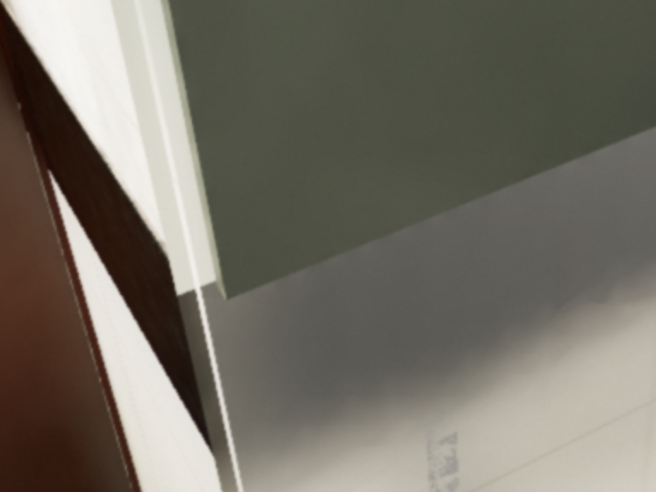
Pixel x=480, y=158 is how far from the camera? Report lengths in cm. Around 64.1 centimeters.
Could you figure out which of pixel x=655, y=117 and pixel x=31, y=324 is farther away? Pixel x=31, y=324.
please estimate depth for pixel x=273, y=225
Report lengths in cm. Around 59.8 centimeters.
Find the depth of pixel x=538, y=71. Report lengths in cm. Around 62.6 centimeters.
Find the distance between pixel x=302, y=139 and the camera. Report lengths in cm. Around 57.7 centimeters.
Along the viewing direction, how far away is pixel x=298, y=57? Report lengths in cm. Around 54.9 centimeters.
